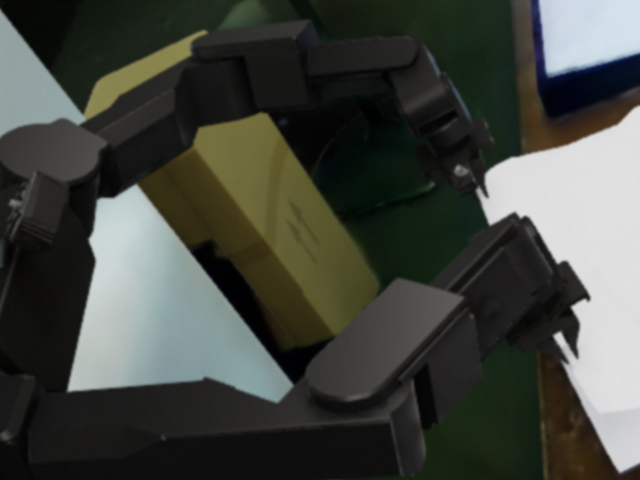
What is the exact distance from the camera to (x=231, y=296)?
274.1 centimetres

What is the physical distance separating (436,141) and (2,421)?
73.6 cm

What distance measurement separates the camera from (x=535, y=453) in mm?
2640

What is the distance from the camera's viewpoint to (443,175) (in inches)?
65.93

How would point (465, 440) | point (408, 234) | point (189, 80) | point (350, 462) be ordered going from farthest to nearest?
1. point (408, 234)
2. point (465, 440)
3. point (189, 80)
4. point (350, 462)

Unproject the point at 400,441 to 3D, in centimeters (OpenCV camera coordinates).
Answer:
(6.8, 17.0, 107.4)

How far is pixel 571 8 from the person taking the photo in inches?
80.50

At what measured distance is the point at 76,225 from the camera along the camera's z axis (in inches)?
55.55

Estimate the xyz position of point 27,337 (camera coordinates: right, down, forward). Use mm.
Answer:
(-281, 94, 1238)

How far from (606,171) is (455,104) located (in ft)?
0.91

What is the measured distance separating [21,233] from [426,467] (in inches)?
67.42

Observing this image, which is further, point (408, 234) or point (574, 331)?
point (408, 234)

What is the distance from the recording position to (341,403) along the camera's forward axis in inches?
41.35

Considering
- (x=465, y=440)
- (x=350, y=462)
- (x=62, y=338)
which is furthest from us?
(x=465, y=440)

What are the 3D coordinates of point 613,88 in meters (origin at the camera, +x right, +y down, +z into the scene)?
(0.446, -0.230, 1.913)

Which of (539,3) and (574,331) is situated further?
(539,3)

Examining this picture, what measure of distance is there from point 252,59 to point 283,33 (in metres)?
0.05

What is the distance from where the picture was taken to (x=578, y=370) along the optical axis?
1.41 metres

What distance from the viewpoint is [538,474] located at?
2.60 m

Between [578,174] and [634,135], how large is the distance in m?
0.11

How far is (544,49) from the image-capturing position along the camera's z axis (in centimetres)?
199.9

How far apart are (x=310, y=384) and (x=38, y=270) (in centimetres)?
37.2

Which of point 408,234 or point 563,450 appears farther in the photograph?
point 408,234
